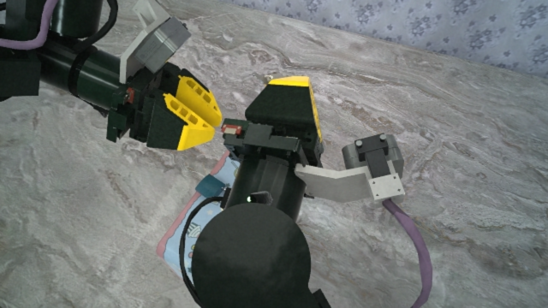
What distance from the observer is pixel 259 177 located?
254mm

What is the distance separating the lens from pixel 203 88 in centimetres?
39.6

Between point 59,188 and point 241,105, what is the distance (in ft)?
1.080

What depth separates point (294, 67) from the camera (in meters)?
0.700

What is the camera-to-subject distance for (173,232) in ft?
1.225

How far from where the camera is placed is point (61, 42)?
0.345 m

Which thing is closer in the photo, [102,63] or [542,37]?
[102,63]

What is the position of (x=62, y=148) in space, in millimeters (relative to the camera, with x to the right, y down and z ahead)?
(-363, -10, 594)

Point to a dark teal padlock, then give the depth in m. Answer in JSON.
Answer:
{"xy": [212, 187], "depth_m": 0.390}

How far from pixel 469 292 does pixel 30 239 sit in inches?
24.30

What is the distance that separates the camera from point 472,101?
642 millimetres

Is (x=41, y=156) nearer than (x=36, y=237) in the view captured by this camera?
No

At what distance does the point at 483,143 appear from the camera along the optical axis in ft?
1.929

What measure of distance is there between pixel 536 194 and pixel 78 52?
25.55 inches

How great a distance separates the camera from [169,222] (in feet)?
1.689

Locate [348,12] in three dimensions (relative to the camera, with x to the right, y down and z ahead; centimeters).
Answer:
(16.2, -30.7, 74.8)

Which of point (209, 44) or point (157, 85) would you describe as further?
point (209, 44)

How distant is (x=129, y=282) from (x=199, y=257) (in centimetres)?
36.7
